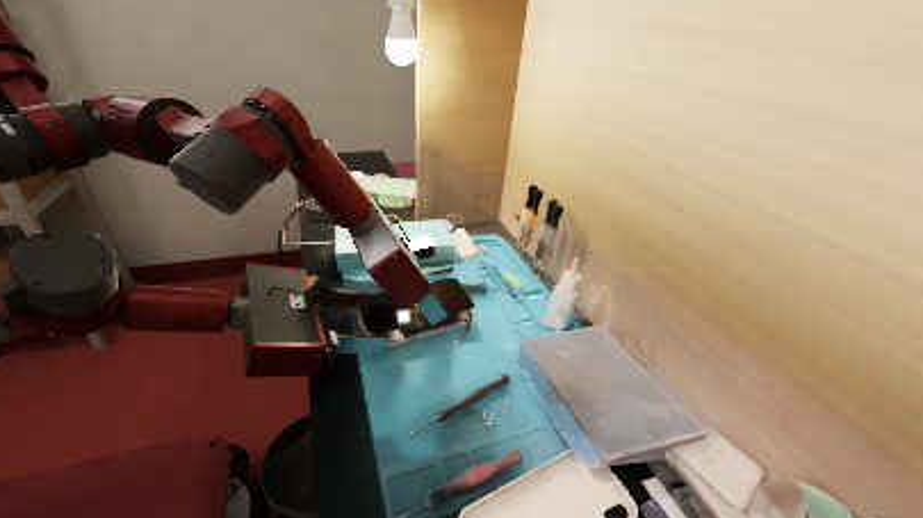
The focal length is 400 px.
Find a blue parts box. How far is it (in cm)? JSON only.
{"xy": [589, 455], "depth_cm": 39.8}
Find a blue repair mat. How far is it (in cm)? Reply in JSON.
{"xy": [434, 359], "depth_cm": 51.8}
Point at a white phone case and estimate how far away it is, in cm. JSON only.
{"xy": [564, 514], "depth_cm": 36.8}
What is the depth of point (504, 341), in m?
0.557
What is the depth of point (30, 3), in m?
1.198
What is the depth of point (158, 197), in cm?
159.3
